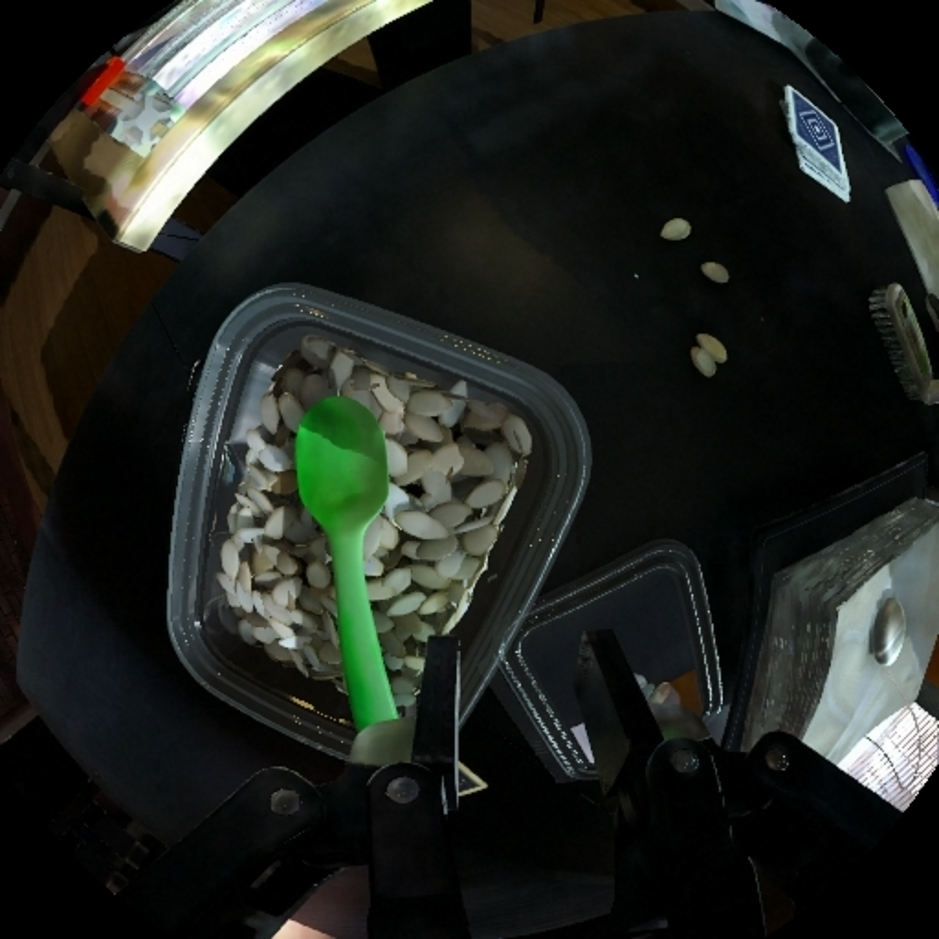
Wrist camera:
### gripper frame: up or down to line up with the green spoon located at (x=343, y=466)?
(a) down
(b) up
(b) up

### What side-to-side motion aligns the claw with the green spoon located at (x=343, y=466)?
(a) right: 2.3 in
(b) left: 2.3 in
(b) left: 2.3 in

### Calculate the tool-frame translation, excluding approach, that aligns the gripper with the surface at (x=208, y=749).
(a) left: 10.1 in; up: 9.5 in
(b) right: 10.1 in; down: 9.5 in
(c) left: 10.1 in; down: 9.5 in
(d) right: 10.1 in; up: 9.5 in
(c) left: 10.1 in; down: 9.5 in

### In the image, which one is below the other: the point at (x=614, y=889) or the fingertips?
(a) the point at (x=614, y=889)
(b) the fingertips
(a) the point at (x=614, y=889)

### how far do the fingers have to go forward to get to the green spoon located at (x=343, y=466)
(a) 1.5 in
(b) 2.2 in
(b) 2.2 in

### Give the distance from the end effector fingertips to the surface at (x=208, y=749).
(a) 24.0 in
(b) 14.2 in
(b) 14.2 in

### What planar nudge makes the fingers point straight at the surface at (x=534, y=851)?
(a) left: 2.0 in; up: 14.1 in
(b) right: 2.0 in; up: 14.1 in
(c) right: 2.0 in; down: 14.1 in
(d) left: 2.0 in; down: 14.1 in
(c) right: 2.0 in; down: 14.1 in

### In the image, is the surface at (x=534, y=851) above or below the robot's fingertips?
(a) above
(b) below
(b) below

